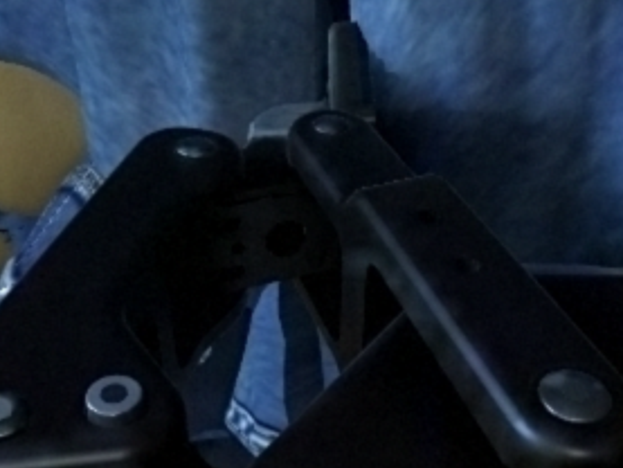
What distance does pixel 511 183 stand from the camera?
148mm

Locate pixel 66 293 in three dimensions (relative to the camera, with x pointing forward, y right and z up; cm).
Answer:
(9.1, -2.5, -0.6)

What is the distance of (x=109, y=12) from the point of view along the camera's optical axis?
0.202 meters

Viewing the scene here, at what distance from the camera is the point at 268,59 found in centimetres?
19.4

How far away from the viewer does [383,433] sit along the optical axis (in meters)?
0.079

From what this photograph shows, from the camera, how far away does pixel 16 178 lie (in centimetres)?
39.2

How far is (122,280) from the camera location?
9.3cm

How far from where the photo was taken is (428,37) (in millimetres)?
141

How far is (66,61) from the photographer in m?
0.255

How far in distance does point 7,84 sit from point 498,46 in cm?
28.0

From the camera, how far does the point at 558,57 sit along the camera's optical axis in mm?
143

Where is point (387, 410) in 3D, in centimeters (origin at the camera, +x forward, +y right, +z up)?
(8.1, 0.7, -1.6)

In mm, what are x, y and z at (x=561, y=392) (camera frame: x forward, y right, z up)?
(74, 21, -13)
